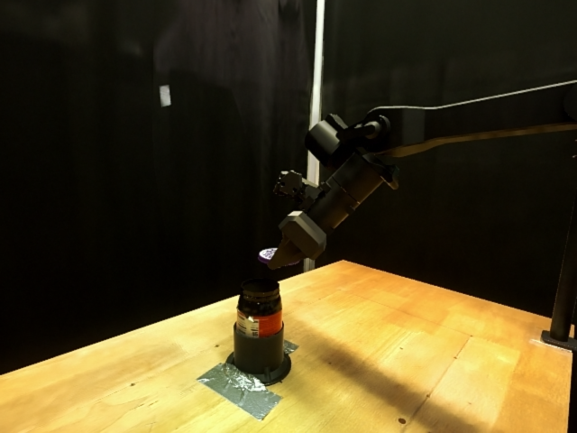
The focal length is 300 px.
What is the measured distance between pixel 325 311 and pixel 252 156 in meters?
0.58

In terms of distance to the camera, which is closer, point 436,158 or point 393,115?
point 393,115

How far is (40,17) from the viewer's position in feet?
1.89

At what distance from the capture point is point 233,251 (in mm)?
1021

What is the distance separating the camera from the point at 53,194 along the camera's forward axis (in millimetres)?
635

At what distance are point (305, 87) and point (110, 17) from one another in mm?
660

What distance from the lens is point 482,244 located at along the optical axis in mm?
764

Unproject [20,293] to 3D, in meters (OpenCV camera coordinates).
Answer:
(-0.566, 0.163, 0.623)

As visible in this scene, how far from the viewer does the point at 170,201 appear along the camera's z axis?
0.87 metres

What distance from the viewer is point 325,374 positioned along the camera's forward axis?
0.46 meters

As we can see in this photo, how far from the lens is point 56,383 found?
41.8cm

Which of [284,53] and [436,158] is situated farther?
[284,53]

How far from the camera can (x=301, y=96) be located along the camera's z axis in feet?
3.67

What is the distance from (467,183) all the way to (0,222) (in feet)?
3.50

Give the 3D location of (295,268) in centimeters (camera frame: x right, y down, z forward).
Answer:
(2.8, 21.7, 123.3)

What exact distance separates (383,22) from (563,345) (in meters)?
0.94

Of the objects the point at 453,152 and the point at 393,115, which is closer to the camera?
the point at 393,115
